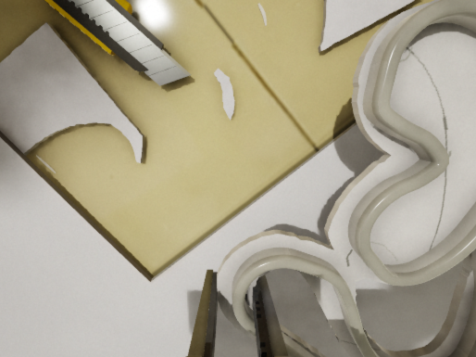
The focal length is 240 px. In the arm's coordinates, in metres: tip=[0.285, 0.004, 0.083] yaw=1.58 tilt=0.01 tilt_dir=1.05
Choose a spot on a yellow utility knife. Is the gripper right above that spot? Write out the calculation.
Yellow utility knife: pixel (119, 22)
Where the gripper would land: (233, 238)
Error right in the image ≈ -0.069 m
Error up in the image ≈ 0.142 m
Image right, in the arm's axes = (cos(yaw), sin(yaw)) = (cos(1.58), sin(1.58)) = (-0.009, 1.000)
Image up, in the arm's axes = (-sin(yaw), cos(yaw)) = (-1.000, -0.009)
Move = error right × image right + error up × image up = -0.069 × (-0.009, 1.000) + 0.142 × (-1.000, -0.009) = (-0.141, -0.070) m
Target = tip + move = (0.285, 0.004) + (-0.141, -0.070) = (0.144, -0.066) m
Length of the move = √((-0.141)² + (-0.070)²) = 0.157 m
Lined up (within 0.02 m)? 0.157 ≥ 0.02, so no
